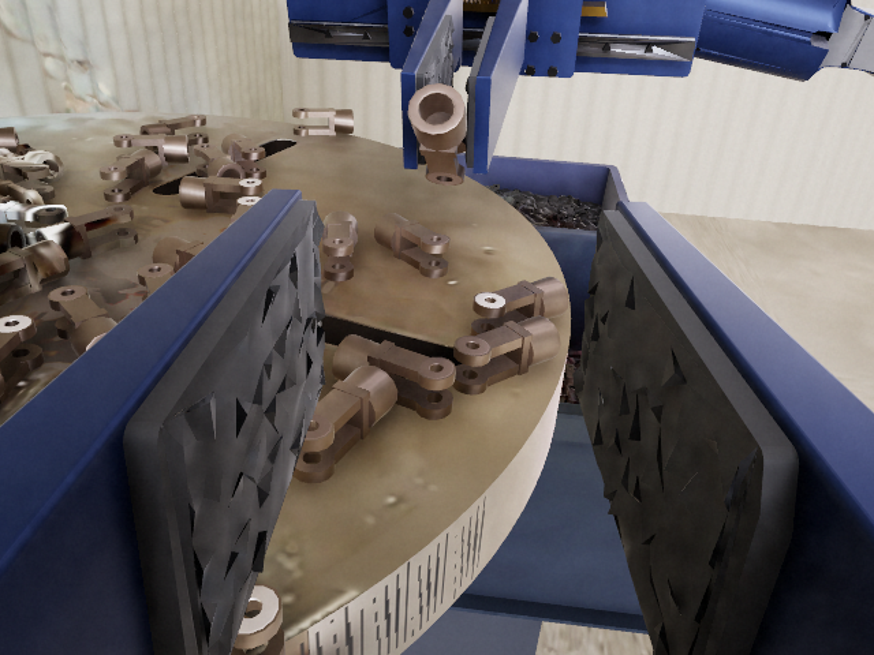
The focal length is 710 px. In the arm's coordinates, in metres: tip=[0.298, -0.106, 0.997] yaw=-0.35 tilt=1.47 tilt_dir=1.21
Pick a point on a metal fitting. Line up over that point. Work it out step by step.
Metal fitting: at (448, 116)
Going straight down, the gripper lands: below the picture
Gap right in the picture ≈ -0.002 m
Gap up in the picture ≈ 0.101 m
Picture right, in the arm's axes = (cos(yaw), sin(yaw)) = (cos(-0.35), sin(-0.35)) = (0.939, -0.343)
Picture up, in the arm's axes = (-sin(yaw), cos(yaw)) = (0.343, 0.939)
Move = gap right × picture right + gap up × picture up = -0.002 × (0.939, -0.343) + 0.101 × (0.343, 0.939) = (0.033, 0.096) m
New position = tip + move = (0.298, -0.106) + (0.033, 0.096) = (0.331, -0.010) m
Distance to move = √(0.033² + 0.096²) = 0.102 m
Lined up before the move (within 0.02 m)? 0.102 ≥ 0.02, so no
